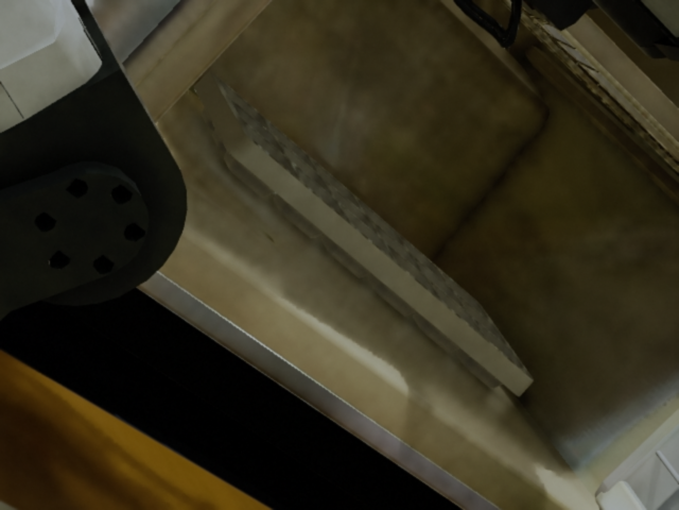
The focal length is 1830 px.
<question>In terms of distance from the camera, does the ice cube tray at (259, 146) exceed the surface at (239, 327)? (yes/no)</question>
<answer>Yes.</answer>
<question>Depth of the surface at (418, 245) from the viewer?</question>
<answer>~1247 millimetres.</answer>
<question>Of the two, the wire rack at (584, 77) and the surface at (572, 170), which is closest to the camera?</question>
<answer>The wire rack at (584, 77).</answer>
<question>How far away does the surface at (405, 260) sit from the point where this was shot?</question>
<answer>~1084 millimetres.</answer>
